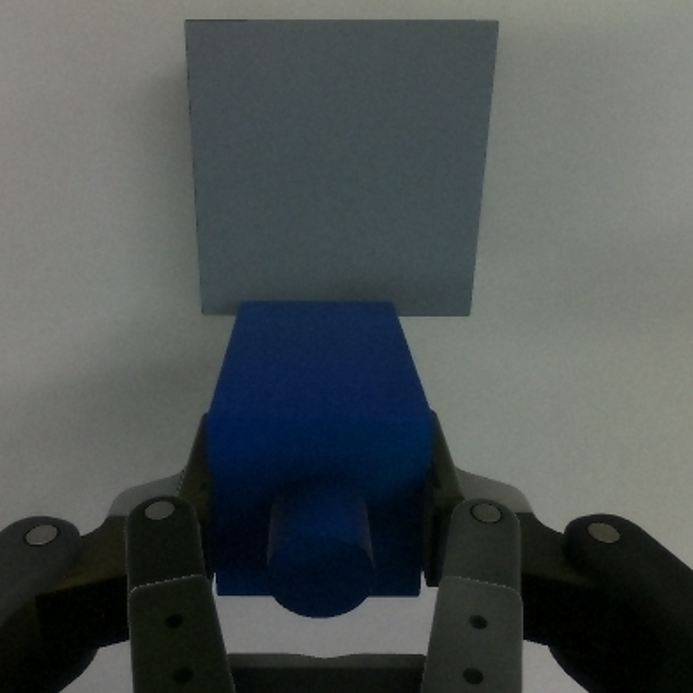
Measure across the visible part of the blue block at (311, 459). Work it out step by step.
Actual size ≈ 4.4 cm
Edges: (208, 459), (430, 459)
Apparent size = 430 - 208 = 222 px
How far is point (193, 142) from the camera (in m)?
0.205
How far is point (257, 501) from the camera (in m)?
0.138
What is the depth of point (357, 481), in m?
0.136
